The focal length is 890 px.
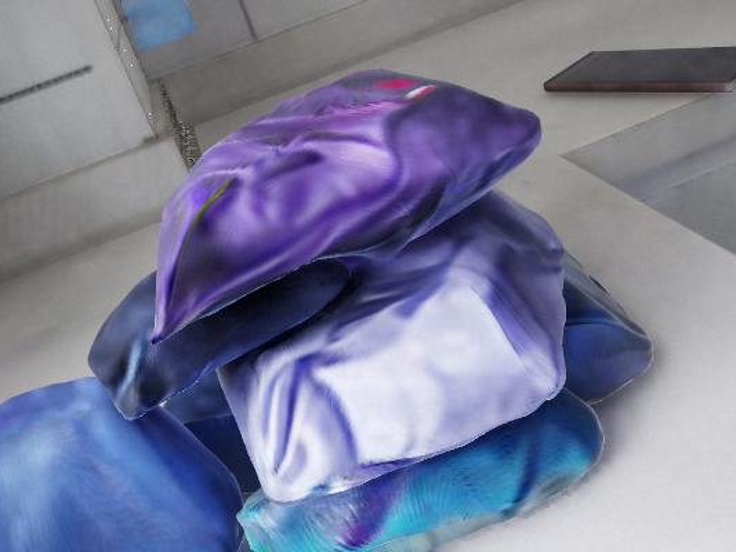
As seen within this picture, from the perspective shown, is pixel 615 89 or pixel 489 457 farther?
pixel 615 89

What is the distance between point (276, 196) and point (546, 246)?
0.126m

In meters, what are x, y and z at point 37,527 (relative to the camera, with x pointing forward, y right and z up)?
(0.322, -0.118, -0.090)

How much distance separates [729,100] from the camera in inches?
25.96

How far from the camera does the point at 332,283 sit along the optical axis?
342 millimetres

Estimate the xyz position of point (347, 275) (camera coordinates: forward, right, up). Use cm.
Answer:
(34.8, -0.8, 0.0)

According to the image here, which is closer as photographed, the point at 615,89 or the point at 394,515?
the point at 394,515

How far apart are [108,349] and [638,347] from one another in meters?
0.217

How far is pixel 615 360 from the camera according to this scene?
0.372 meters

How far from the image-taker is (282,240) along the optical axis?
320mm

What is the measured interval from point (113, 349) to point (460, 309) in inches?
5.35

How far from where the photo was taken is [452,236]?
0.364m

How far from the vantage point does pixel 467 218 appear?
37.2 cm

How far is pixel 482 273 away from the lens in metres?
0.332

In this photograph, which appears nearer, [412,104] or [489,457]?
[489,457]

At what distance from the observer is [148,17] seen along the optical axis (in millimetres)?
356

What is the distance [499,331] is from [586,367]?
0.252 ft
